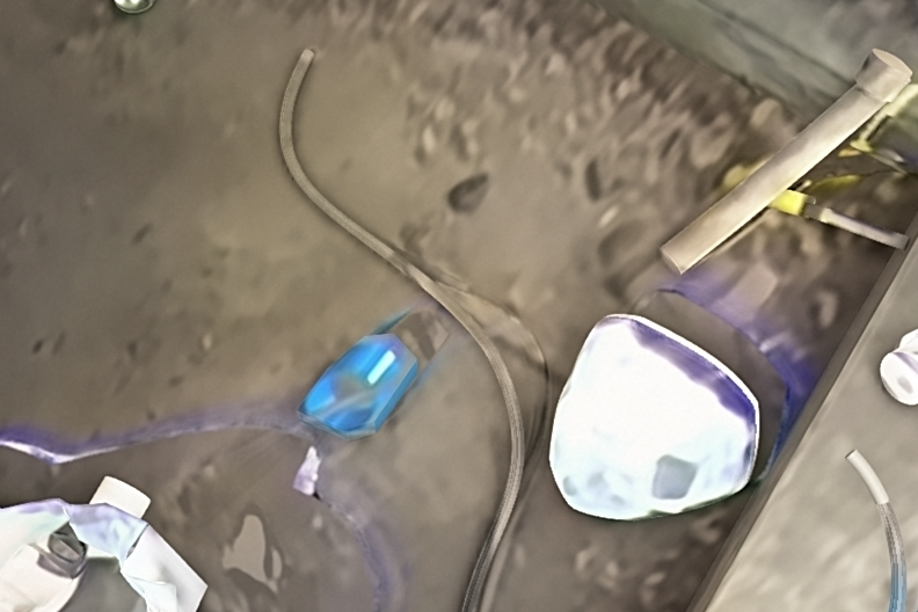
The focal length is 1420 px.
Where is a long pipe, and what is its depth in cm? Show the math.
Position in the image: (803, 152)
Edges: (673, 270), (899, 59)
Size in the image = √((899 − 673)² + (270 − 59)²) = 309 px
Actual size ≈ 20.9 cm
Depth = focal length × actual size ÷ size in the image = 1420 × 20.9 ÷ 309 = 96.0 cm
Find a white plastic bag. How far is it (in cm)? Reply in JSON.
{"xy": [30, 594], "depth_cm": 91.1}
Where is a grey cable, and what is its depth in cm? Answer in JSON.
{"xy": [291, 160], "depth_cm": 105.1}
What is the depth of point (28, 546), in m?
0.927
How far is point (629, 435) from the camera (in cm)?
94.3
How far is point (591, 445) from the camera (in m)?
0.943
